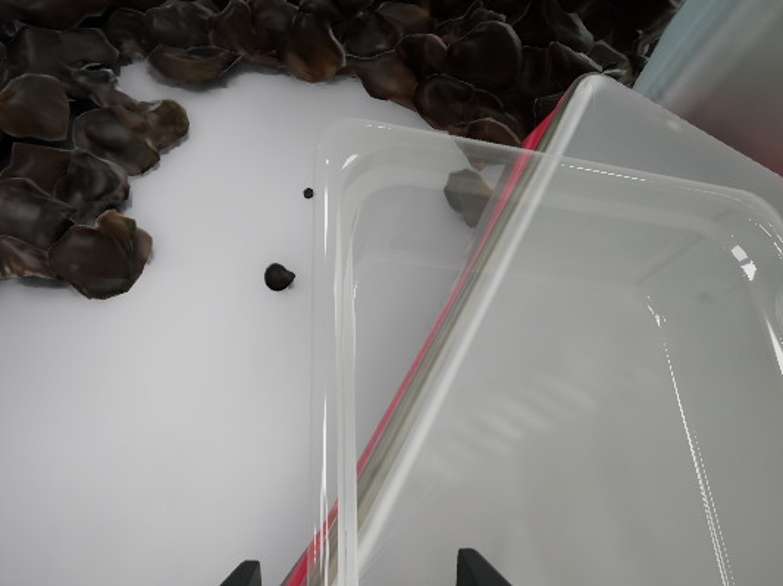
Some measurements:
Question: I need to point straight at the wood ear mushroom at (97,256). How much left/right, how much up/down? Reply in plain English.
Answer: Go 11.1 centimetres left and 2.4 centimetres up.

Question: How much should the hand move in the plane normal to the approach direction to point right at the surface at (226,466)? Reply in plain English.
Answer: You'd move 5.4 centimetres left and 5.6 centimetres down.

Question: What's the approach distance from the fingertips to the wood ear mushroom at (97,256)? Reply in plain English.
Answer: About 15.5 centimetres along the axis.

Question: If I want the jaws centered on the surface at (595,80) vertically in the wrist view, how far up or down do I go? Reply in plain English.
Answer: A correction of 9.5 centimetres up.

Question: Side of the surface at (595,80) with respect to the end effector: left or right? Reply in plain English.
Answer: The answer is right.

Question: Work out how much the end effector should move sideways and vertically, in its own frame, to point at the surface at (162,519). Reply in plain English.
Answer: It's 7.6 centimetres left and 6.9 centimetres down in the gripper's frame.

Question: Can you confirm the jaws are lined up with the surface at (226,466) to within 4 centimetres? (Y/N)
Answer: N

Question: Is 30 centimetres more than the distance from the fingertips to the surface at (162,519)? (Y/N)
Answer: Y

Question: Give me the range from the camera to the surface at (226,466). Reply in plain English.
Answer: It's 24.0 centimetres away.

